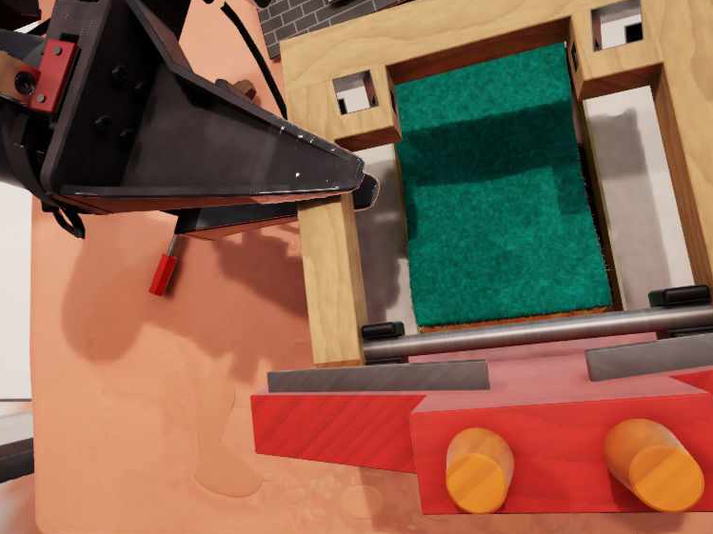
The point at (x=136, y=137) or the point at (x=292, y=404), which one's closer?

the point at (x=292, y=404)

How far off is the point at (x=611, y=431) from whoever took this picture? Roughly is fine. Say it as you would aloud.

three inches

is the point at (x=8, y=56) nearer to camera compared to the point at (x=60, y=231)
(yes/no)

yes

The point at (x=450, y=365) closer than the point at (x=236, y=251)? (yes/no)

yes

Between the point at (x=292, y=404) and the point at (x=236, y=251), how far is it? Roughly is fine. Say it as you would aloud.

nine inches

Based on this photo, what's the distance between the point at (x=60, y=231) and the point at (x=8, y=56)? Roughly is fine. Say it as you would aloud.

ten inches

